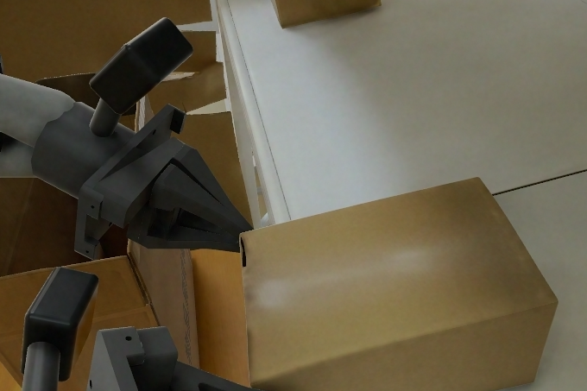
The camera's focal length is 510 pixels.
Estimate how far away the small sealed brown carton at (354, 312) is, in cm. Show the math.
Actual span ≈ 16.6 cm
Edges: (247, 337), (540, 271)
Apparent span = √((540 − 247)² + (337 − 271)²) = 300 px
Distance from the camera = focal length × actual span / apparent span = 510 × 16.6 / 300 = 28.2 cm
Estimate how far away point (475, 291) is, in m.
0.28
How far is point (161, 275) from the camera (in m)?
0.51
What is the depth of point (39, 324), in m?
0.23
